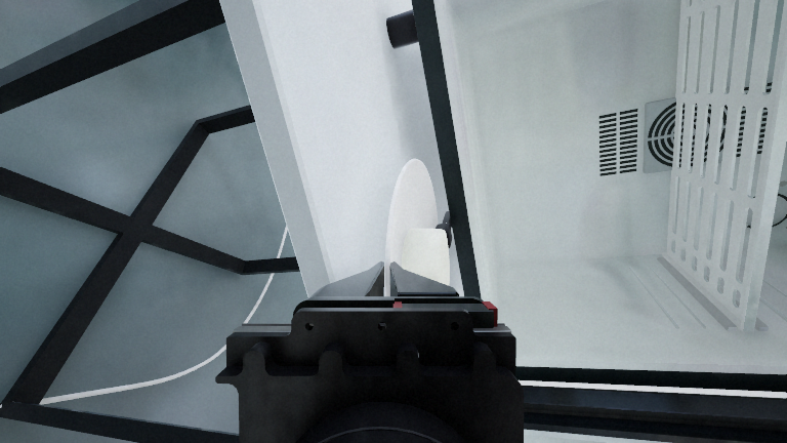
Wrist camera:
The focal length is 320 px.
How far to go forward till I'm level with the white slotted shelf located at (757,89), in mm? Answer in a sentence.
The approach-axis offset between the TCP and the white slotted shelf located at (757,89) is 100 mm.
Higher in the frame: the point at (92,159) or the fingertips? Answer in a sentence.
In the frame, the point at (92,159) appears higher than the fingertips.
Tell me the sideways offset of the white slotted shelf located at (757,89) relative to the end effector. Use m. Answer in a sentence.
The lateral move that lines the hand up with the white slotted shelf located at (757,89) is 0.325 m right.
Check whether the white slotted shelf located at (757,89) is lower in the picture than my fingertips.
No.
